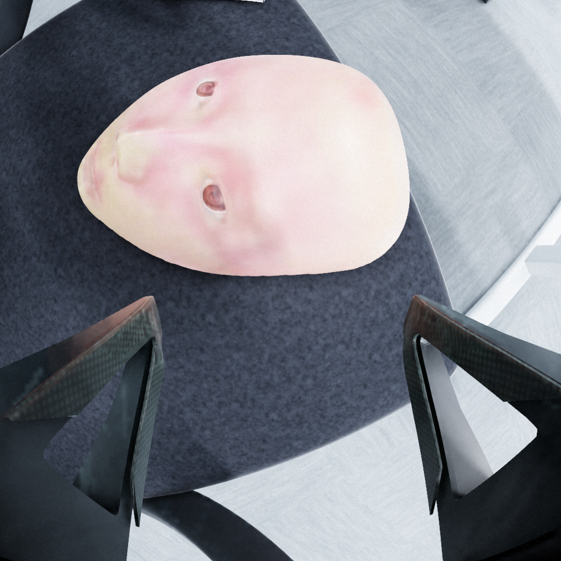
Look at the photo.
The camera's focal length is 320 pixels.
Compare the depth of the surface at (406, 116) and the surface at (252, 434). Which is farther?
Answer: the surface at (406, 116)
In this photo, does the surface at (375, 77) lie less than 60 inches from the point the shot was taken from?
Answer: yes
What's the distance from my viewpoint to the surface at (167, 393)? A rough figure will do.
Answer: 8 inches
What's the distance to the surface at (29, 58) from the camera position? A rough figure will do.
Answer: 6 inches
From the camera, how far is the surface at (203, 531)? A rough figure will do.
Answer: 7 inches
Give the depth of the surface at (289, 44) relative to the camera. A rough figure will do.
Answer: 7 inches
